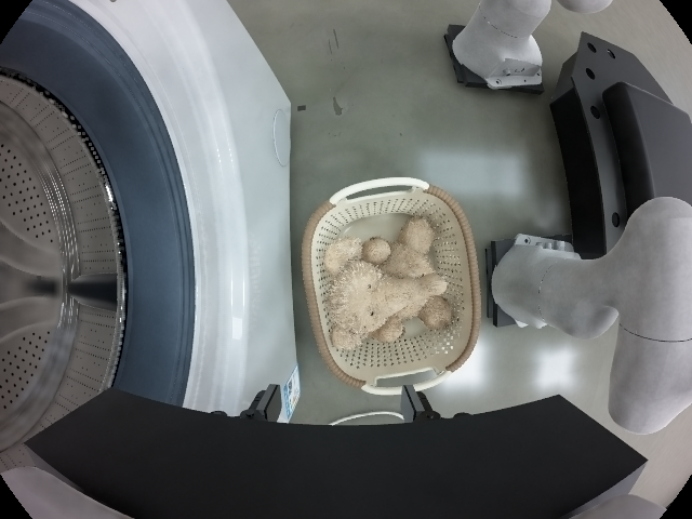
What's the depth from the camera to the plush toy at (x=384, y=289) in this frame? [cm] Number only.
37.9
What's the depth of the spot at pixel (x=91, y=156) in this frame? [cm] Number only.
17.9
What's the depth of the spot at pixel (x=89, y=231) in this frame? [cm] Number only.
33.9
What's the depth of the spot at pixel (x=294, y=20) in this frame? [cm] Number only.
50.0
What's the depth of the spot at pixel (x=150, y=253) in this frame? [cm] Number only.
21.7
